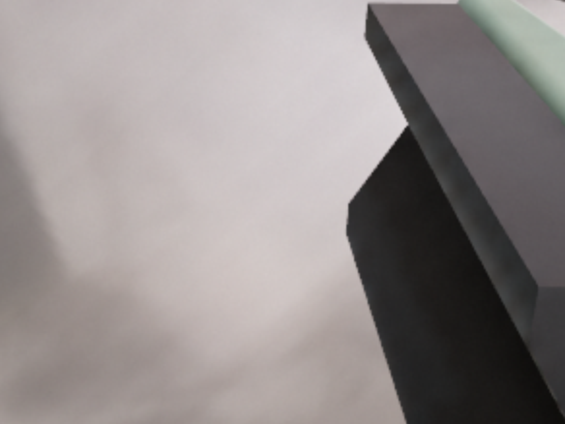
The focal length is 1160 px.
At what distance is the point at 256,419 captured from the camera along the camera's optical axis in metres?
0.248

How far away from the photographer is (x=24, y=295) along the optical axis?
0.716 feet

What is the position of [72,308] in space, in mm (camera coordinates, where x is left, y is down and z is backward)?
(41, 19, -223)

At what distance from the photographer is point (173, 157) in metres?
0.217

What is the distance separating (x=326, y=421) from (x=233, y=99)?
7.8 cm

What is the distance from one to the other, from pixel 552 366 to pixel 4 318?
17.7 centimetres

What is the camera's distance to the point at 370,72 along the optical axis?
22.4 cm

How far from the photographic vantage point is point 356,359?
0.250 m

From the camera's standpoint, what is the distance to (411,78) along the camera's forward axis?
0.265ft

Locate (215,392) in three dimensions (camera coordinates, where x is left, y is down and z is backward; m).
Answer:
(0.014, 0.038, -0.241)

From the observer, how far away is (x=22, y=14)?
0.647 feet

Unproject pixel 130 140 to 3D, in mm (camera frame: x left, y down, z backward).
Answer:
(28, -13, -213)

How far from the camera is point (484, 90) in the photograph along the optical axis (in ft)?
0.258

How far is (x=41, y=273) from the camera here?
218 millimetres
